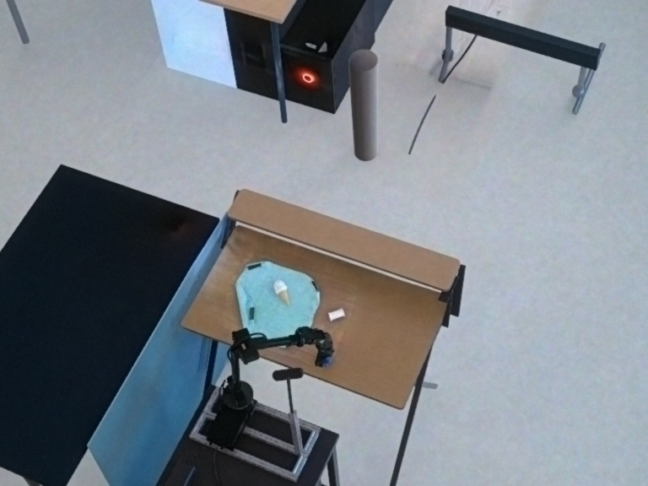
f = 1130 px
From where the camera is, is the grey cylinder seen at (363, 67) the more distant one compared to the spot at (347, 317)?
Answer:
yes
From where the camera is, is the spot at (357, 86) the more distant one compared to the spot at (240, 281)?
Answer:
yes
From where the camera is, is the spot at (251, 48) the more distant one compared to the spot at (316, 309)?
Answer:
yes
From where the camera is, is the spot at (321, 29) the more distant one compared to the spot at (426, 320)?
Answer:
yes
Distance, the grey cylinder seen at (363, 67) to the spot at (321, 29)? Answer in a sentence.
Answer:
My estimate is 0.43 m.
